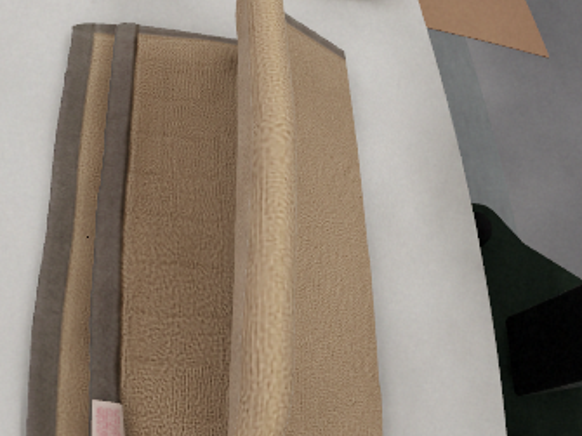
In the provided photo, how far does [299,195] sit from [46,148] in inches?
6.35

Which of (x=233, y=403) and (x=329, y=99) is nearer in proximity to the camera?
(x=233, y=403)

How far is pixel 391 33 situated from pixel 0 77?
32.3cm

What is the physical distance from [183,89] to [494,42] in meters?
1.693

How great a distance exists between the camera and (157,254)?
303 mm

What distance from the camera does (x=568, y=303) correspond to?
794 millimetres

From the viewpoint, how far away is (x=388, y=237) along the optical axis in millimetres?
370

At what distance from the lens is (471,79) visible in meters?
1.643

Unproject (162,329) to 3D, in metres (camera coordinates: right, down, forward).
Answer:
(-0.069, 0.061, 0.287)

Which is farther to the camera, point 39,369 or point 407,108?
point 407,108

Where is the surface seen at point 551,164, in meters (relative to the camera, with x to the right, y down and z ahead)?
(0.835, -0.155, 1.606)

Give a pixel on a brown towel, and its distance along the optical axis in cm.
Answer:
[228,358], 29.2 cm

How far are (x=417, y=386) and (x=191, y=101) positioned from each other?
23.8cm

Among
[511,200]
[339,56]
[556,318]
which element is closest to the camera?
[339,56]

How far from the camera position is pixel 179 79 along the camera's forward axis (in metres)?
0.356

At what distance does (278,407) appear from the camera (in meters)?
0.153

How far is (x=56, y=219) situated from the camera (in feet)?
0.973

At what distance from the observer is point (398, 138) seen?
1.340 feet
